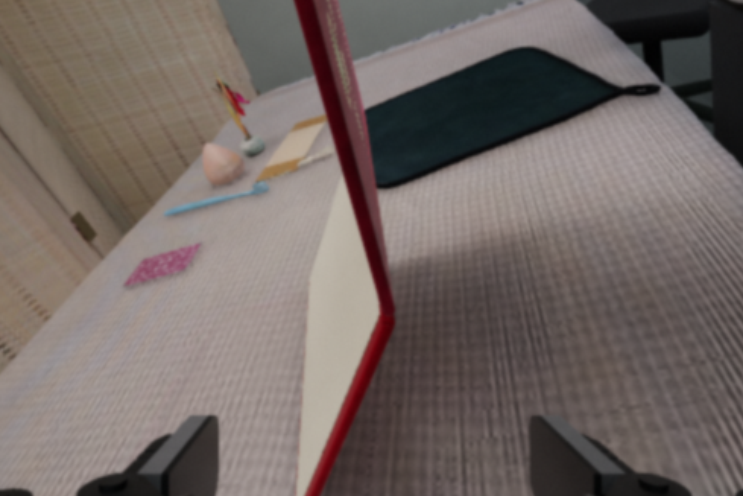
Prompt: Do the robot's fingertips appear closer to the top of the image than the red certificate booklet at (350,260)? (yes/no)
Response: No.

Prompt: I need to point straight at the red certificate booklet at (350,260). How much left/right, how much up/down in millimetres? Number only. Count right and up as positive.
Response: -8, 45

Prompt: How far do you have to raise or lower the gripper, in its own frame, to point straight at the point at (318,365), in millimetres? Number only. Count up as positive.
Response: -19

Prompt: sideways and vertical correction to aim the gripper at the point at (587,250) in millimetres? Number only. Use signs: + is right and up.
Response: 165, 48

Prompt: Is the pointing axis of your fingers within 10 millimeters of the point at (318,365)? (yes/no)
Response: No.

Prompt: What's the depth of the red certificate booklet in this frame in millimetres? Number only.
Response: 280

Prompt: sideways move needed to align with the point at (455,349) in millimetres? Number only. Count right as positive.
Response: 63

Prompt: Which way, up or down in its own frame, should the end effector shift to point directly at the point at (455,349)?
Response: down

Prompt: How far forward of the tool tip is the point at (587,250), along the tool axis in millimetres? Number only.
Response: 226

